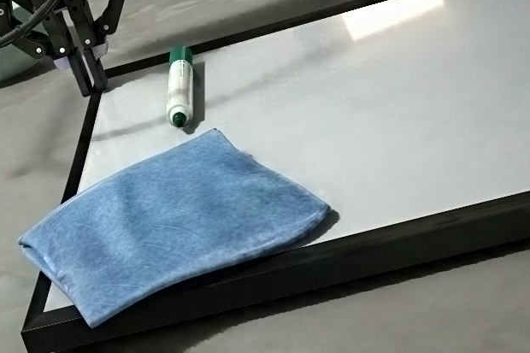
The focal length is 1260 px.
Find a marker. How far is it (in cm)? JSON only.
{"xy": [184, 118], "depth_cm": 87.8}
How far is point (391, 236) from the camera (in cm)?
64.0
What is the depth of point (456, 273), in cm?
63.3
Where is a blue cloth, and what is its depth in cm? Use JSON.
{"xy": [209, 218], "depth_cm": 68.7}
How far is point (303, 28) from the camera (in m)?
1.021
